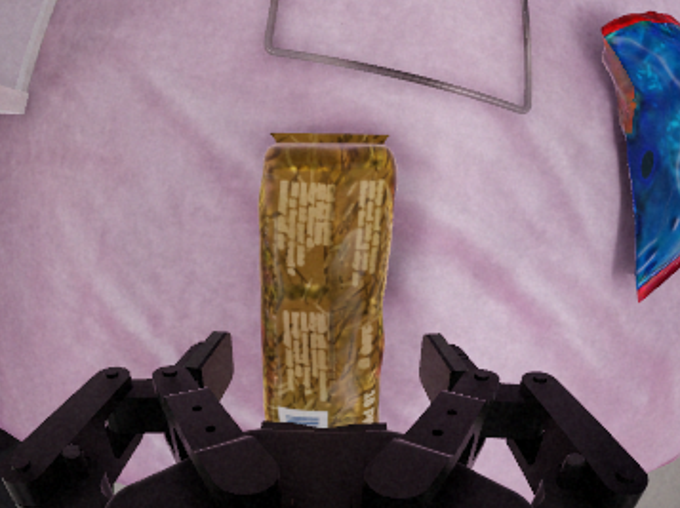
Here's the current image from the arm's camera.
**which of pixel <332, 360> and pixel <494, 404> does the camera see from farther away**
pixel <332, 360>

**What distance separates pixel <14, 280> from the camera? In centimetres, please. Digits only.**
18.0

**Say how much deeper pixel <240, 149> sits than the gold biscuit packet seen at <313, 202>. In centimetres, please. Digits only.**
4.3

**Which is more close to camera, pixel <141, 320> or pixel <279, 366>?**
pixel <279, 366>

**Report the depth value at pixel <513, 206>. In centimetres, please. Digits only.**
18.4

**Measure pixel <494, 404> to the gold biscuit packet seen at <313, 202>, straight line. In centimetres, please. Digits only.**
9.2

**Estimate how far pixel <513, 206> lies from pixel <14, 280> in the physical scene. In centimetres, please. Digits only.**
32.8

